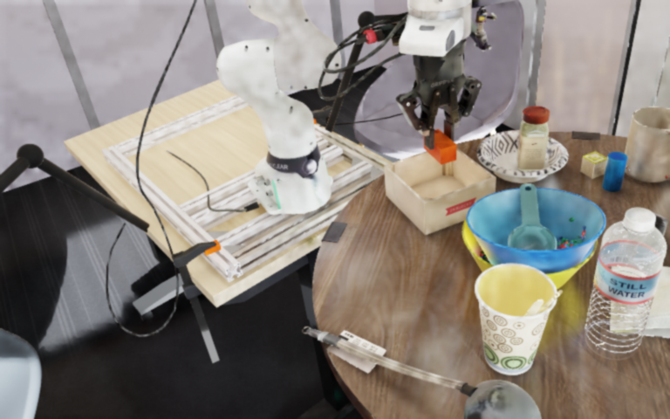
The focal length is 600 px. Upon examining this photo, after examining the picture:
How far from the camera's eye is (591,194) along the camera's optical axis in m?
0.985

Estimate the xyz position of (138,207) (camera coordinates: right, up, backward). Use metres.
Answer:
(-0.515, 0.006, -1.569)

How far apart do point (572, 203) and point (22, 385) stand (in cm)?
141.7

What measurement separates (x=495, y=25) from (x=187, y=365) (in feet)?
6.422

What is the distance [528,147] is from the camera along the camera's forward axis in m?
1.021

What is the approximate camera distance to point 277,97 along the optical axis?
1.258 meters

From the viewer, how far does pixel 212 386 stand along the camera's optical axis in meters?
2.028

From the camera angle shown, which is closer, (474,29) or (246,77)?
(246,77)

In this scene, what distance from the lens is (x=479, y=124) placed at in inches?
105.65

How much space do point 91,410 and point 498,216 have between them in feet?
5.492

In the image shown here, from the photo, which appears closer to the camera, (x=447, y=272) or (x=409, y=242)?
(x=447, y=272)

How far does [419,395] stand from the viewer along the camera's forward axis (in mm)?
703

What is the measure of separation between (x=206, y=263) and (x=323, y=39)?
1.823 feet

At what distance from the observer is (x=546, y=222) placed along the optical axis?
0.866 metres

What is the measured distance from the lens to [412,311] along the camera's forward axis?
2.672 ft

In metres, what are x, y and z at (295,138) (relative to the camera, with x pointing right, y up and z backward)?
(-0.085, 0.152, -1.280)
